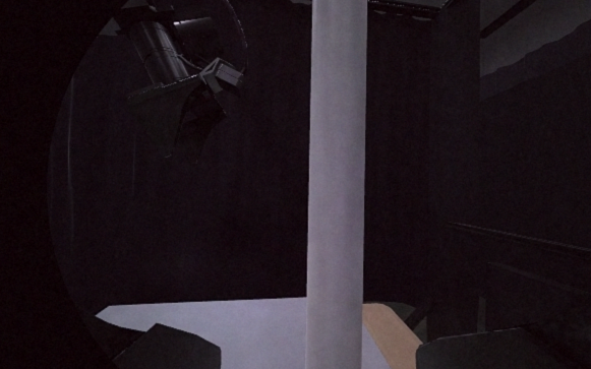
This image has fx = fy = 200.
Camera distance of the long cylindrical rod at <328, 185>? Reply in plain English.
Answer:
The distance from the camera to the long cylindrical rod at <328, 185> is 6.9 cm.
Camera distance of point <328, 216>? Reply in plain English.
Answer:
The distance from the camera to point <328, 216> is 6.8 cm.
Camera distance of point <568, 316>? Reply in plain English.
Answer:
The distance from the camera to point <568, 316> is 3.6 cm.
Camera distance of point <433, 17>? Reply in plain English.
Answer:
The distance from the camera to point <433, 17> is 115.2 cm.
Camera distance of point <332, 5>? Reply in plain English.
Answer:
The distance from the camera to point <332, 5> is 7.0 cm.
